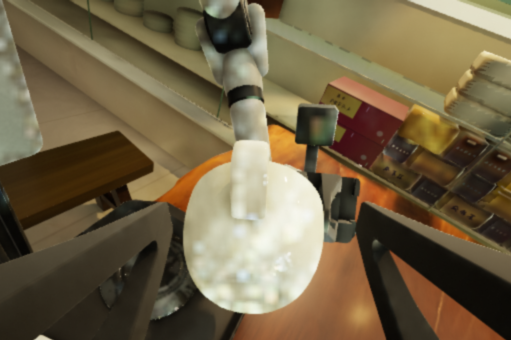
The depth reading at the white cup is 5.4 in.
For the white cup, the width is 3.7 in.
